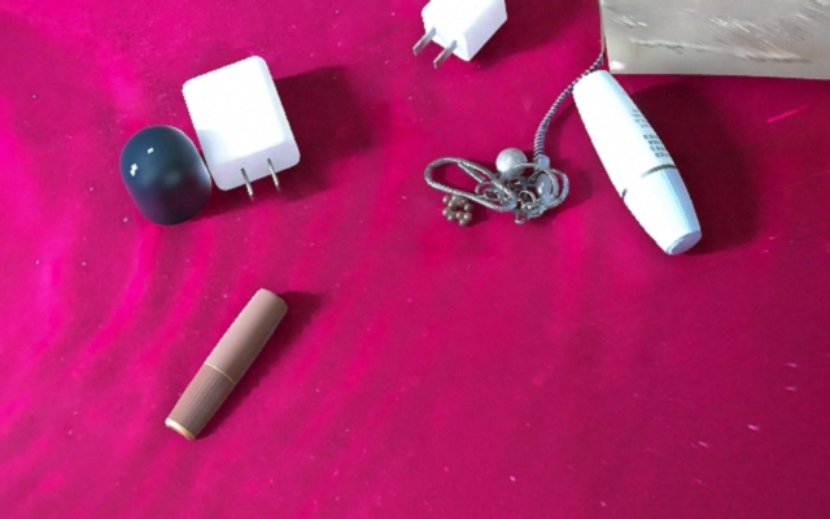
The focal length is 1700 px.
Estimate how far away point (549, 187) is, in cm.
75.9
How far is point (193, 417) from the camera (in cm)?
72.6
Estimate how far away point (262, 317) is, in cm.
74.1
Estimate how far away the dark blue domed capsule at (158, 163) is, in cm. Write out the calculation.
Physical size ≈ 4.8 cm
Edge pixels: (142, 129), (187, 220)
Size in the image = √((187 − 142)² + (220 − 129)²) = 102 px
Distance from the camera = focal length × physical size / size in the image = 1700 × 4.8 / 102 = 80.0 cm
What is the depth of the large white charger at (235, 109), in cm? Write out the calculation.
Physical size ≈ 5.4 cm
Edge pixels: (220, 68), (260, 177)
Size in the image = √((260 − 220)² + (177 − 68)²) = 116 px
Distance from the camera = focal length × physical size / size in the image = 1700 × 5.4 / 116 = 79.1 cm
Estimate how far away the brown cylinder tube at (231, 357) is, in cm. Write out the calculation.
Physical size ≈ 5.2 cm
Edge pixels: (207, 391), (276, 295)
Size in the image = √((276 − 207)² + (391 − 295)²) = 118 px
Distance from the camera = focal length × physical size / size in the image = 1700 × 5.2 / 118 = 74.9 cm
